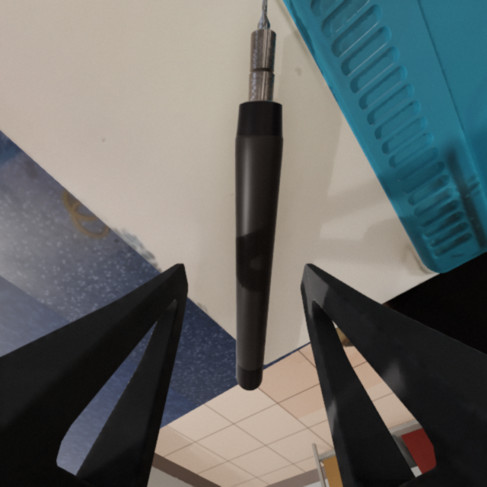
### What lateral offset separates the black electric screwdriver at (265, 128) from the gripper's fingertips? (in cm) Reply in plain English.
0.7 centimeters to the right or so.

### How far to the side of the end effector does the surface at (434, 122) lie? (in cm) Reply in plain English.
7.1 centimeters to the right, more or less.

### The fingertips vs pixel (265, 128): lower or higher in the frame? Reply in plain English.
The fingertips are lower in the frame.

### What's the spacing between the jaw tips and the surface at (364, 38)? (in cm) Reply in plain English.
The surface at (364, 38) is 9.2 centimeters away.

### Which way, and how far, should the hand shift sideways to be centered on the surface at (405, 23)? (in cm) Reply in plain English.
Just about 5.2 centimeters to the right.

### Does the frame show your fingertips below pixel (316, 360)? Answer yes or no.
No.

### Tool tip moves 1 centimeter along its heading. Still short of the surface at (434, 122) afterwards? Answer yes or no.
Yes.

